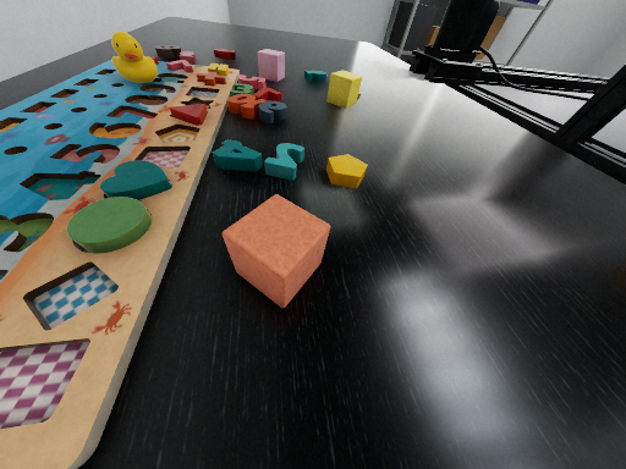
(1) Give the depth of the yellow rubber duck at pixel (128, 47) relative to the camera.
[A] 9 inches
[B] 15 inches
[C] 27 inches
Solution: [A]
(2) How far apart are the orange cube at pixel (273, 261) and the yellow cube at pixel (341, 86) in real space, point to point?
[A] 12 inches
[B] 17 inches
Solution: [A]
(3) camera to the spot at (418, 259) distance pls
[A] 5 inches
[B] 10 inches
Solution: [A]
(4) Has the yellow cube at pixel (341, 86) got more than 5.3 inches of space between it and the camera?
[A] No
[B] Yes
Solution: [B]
